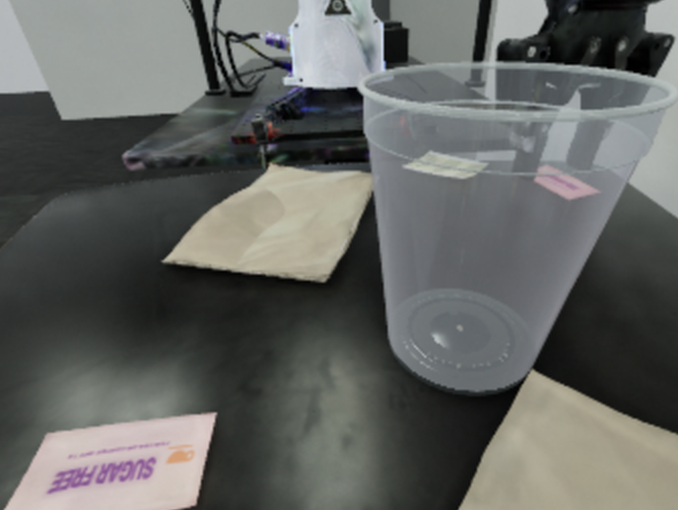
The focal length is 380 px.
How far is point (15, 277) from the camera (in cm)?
23.7
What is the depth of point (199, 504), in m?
0.12
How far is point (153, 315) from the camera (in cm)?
20.3
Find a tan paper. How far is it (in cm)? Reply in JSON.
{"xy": [224, 240], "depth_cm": 25.6}
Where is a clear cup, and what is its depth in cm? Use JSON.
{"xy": [476, 240], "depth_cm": 11.0}
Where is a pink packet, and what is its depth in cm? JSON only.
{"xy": [171, 474], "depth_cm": 13.0}
